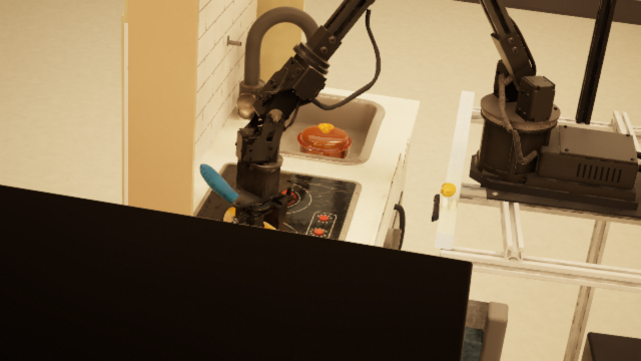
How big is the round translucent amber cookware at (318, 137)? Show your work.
True size ≈ 8.1 cm
Edges: (297, 137), (349, 137)
Size in pixels = 349 - 297 = 52 px
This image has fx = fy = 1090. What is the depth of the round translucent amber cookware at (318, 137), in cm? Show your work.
Distance from the camera = focal length × true size / size in pixels = 1090 × 8.1 / 52 = 169.8 cm
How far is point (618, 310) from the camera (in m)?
2.52
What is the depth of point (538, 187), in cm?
134.1
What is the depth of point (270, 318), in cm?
80.0
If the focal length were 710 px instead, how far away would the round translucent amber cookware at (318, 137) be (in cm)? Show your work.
Distance from the camera = focal length × true size / size in pixels = 710 × 8.1 / 52 = 110.6 cm
